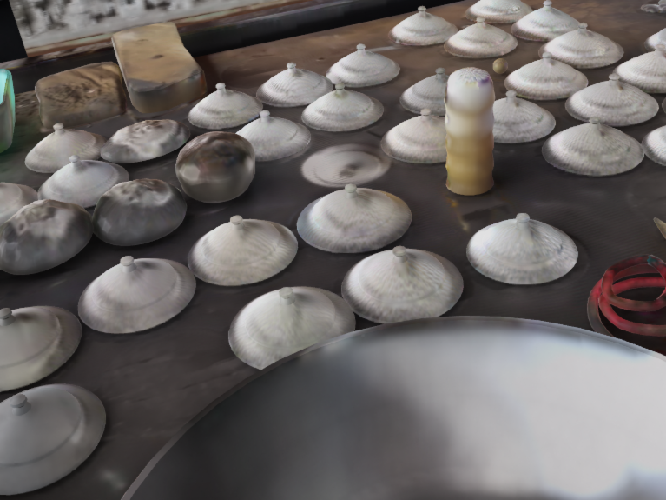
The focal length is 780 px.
1. Which is farther away in this picture, the whitish-grey lid located at column 424, row 295 or the surface at column 393, row 341?
the whitish-grey lid located at column 424, row 295
2. Which is farther away in this picture, the surface at column 445, row 410 or the surface at column 190, row 192?
the surface at column 190, row 192
3. Which is farther away in this picture, the surface at column 482, row 483 or the surface at column 9, row 264?
the surface at column 9, row 264
4. How distant is the lumpy grey dome located at column 41, row 236 from the whitish-grey lid located at column 424, row 295, in millimetres?
roughly 107 millimetres
5. What's the distance from my viewpoint to the lumpy grey dome located at column 41, row 236, in millimetres?
roughly 214 millimetres
6. Find the distance between the surface at column 546, row 246 and the camera. Measure in millimetres.
roughly 195 millimetres
7. i need the depth for the surface at column 306, row 223
Measure in millimetres.
roughly 221 millimetres
